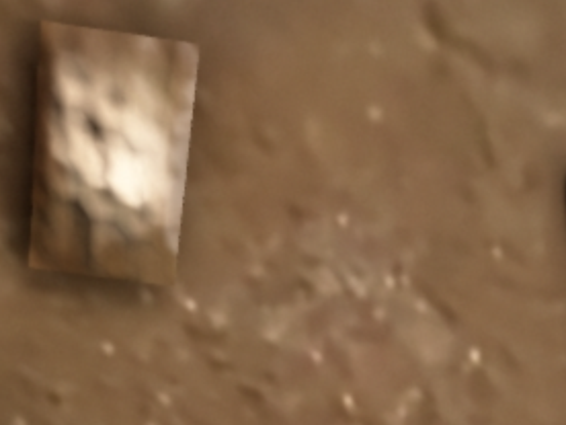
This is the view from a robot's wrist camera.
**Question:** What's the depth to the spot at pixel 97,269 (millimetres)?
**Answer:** 127

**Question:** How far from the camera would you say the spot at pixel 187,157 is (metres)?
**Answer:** 0.126

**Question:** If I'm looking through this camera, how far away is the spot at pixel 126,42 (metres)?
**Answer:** 0.121

